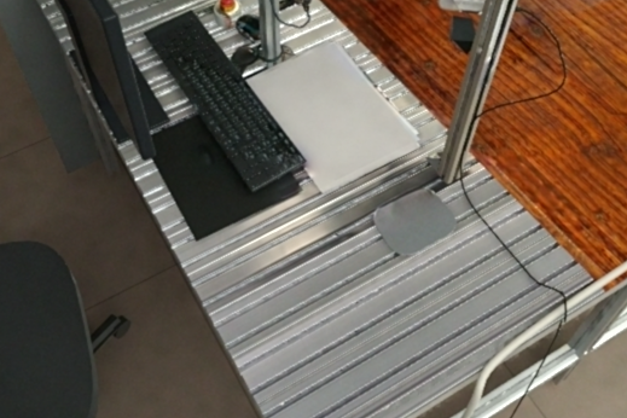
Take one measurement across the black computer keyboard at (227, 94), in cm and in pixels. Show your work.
Real size: about 11.3 cm
Endpoints: (199, 114), (246, 82)
Size in pixels = sqrt((246 - 199)^2 + (114 - 82)^2) = 57 px
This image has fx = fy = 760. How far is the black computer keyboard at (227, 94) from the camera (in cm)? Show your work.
Distance = focal length * real size / size in pixels = 760 * 11.3 / 57 = 150.7 cm
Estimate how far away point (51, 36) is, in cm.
187.6
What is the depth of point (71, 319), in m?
1.494
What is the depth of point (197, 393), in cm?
187.8
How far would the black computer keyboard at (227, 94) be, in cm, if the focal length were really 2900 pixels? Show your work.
Distance = focal length * real size / size in pixels = 2900 * 11.3 / 57 = 574.9 cm
